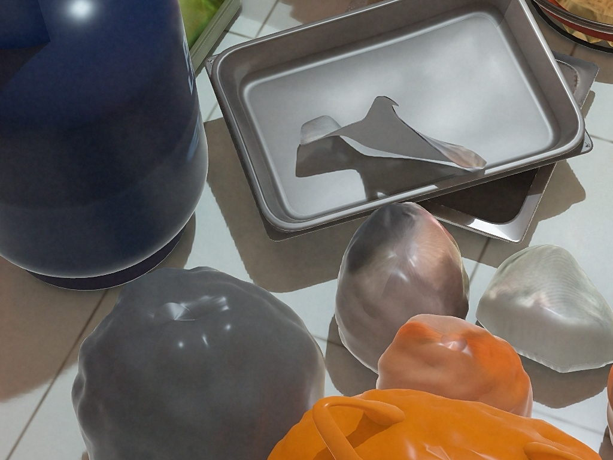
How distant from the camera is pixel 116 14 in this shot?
5.407 ft

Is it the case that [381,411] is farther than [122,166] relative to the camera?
No

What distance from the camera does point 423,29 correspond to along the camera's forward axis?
2036 mm

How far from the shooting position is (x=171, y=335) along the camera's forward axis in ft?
5.070

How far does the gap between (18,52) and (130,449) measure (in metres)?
0.412

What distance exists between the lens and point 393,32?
6.659 ft

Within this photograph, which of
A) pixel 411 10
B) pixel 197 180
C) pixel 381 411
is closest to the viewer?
pixel 381 411

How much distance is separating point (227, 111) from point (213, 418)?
51.1 centimetres

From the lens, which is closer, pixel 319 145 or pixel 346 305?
pixel 346 305

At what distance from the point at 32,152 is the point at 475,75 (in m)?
0.604

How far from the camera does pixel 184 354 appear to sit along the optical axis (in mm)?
1535

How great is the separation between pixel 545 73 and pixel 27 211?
2.143ft

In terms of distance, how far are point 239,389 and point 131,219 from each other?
32.2 centimetres

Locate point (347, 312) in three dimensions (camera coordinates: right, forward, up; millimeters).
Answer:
(46, 1801, -92)

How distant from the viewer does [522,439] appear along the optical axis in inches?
58.61

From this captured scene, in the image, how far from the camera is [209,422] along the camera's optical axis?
1550 mm

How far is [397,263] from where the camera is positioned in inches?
69.84

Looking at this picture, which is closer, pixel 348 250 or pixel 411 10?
pixel 348 250

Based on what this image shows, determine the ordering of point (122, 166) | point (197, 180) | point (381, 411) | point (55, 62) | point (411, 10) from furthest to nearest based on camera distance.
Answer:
point (411, 10), point (197, 180), point (122, 166), point (55, 62), point (381, 411)

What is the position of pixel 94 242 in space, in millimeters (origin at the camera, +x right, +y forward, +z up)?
(-237, 1810, -14)

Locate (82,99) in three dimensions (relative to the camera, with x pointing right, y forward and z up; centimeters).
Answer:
(-22.6, 163.3, 13.2)

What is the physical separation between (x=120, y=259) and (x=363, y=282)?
0.940ft

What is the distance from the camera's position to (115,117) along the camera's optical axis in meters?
1.663
